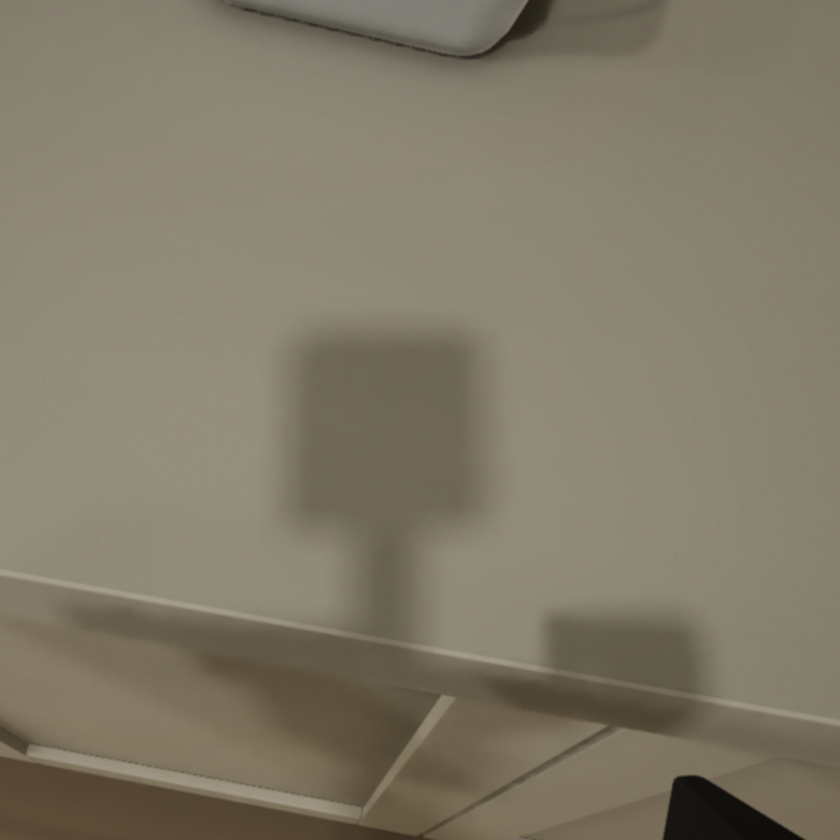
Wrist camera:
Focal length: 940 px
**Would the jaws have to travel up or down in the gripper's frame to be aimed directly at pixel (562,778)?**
down

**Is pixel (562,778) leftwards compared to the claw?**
no

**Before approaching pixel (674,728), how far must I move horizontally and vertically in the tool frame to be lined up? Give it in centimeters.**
9.2 centimetres right and 6.6 centimetres down

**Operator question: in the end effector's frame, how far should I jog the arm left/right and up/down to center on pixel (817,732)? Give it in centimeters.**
11.5 centimetres right and 5.4 centimetres down

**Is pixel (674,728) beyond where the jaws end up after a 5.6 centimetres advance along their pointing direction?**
yes

